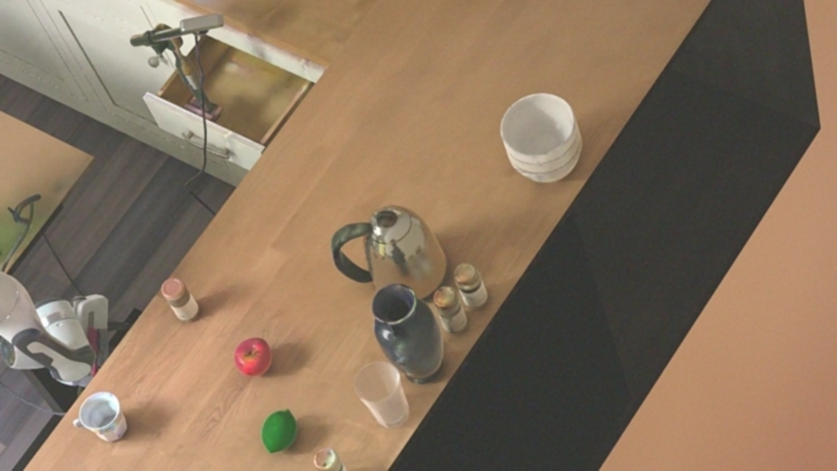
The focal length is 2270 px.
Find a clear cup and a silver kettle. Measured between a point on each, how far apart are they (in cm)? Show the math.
Clear cup: pixel (380, 378), depth ≈ 437.6 cm
Silver kettle: pixel (422, 268), depth ≈ 445.6 cm
Offset in the image plane ≈ 22.5 cm
Depth offset = 445.6 - 437.6 = 8.0 cm
Distance = sqrt(offset in the image plane^2 + depth offset^2) = sqrt(22.5^2 + 8.0^2) = 23.9 cm
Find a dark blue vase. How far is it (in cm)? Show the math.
Position in the image: (420, 329)
Opposite edges: (380, 348), (437, 319)
Apparent span = sqrt((437 - 380)^2 + (348 - 319)^2) = 64 px
Physical span ≈ 12.1 cm
Depth = focal length * physical span / apparent span = 2270 * 12.1 / 64 = 429.2 cm
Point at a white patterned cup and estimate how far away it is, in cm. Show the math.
Position in the image: (106, 408)
Opposite edges: (82, 404), (126, 426)
Apparent span = sqrt((126 - 82)^2 + (426 - 404)^2) = 49 px
Physical span ≈ 10.0 cm
Depth = focal length * physical span / apparent span = 2270 * 10.0 / 49 = 463.3 cm
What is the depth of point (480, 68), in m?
4.814
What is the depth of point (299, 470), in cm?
440.5
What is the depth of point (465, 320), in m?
4.472
